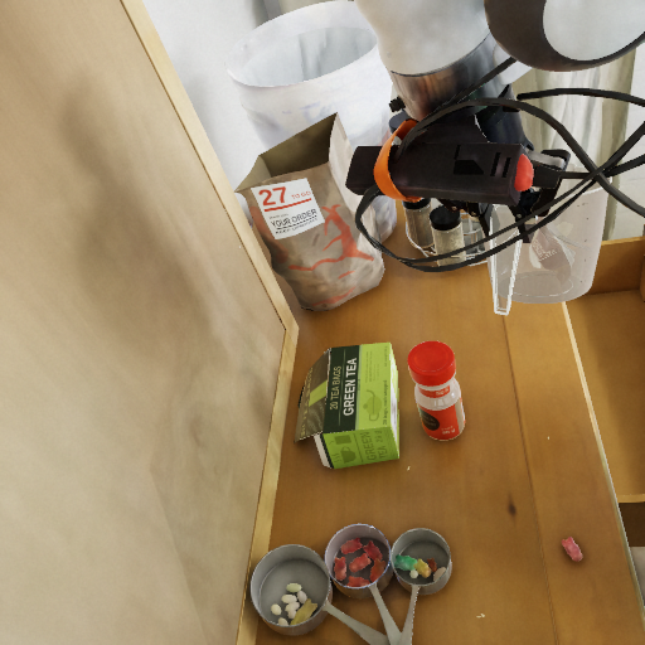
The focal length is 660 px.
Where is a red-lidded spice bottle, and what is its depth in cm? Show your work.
Location: (435, 418)
Edge pixels: (419, 412), (462, 403)
Apparent size = √((462 - 419)² + (412 - 403)²) = 44 px
Real size ≈ 5.1 cm
Distance = focal length × real size / apparent size = 660 × 5.1 / 44 = 76.5 cm
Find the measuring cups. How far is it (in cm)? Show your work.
Location: (285, 572)
Edge pixels: (252, 576), (440, 589)
Apparent size = √((440 - 252)² + (589 - 576)²) = 188 px
Real size ≈ 20.0 cm
Distance = focal length × real size / apparent size = 660 × 20.0 / 188 = 70.2 cm
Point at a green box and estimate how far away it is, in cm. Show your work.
Location: (371, 417)
Edge pixels: (344, 346), (347, 467)
Apparent size = √((347 - 344)² + (467 - 346)²) = 121 px
Real size ≈ 15.5 cm
Distance = focal length × real size / apparent size = 660 × 15.5 / 121 = 84.5 cm
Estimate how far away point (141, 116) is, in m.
0.64
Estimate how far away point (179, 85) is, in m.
0.73
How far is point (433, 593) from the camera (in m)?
0.69
